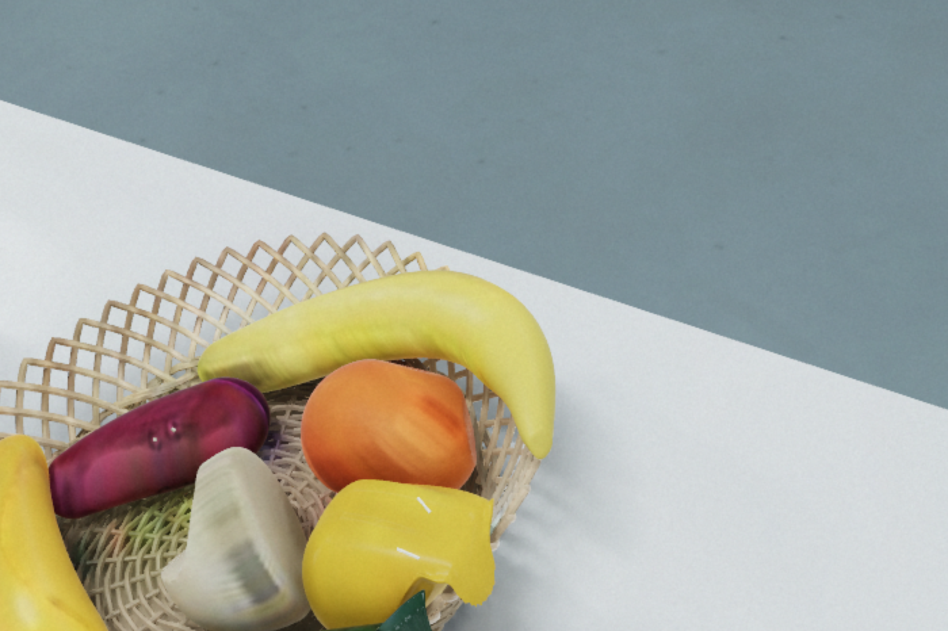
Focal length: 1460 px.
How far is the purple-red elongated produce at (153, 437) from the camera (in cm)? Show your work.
Actual size ≈ 4.3 cm
Endpoints: (141, 405), (173, 490)
Apparent size = sqrt((173 - 141)^2 + (490 - 405)^2) = 91 px
Depth = focal length * actual size / apparent size = 1460 * 4.3 / 91 = 69.0 cm
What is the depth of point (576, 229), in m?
1.870
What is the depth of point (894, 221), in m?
1.798
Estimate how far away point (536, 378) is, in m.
0.606
